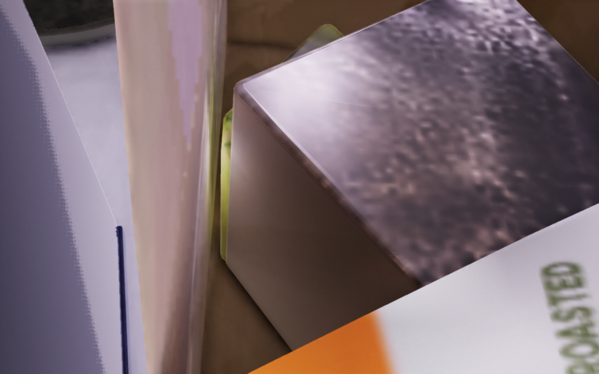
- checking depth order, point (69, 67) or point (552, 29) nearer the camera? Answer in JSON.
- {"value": "point (552, 29)"}
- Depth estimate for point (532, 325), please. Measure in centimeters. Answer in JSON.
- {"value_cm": 10.2}
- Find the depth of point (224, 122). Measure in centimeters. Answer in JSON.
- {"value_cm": 20.6}
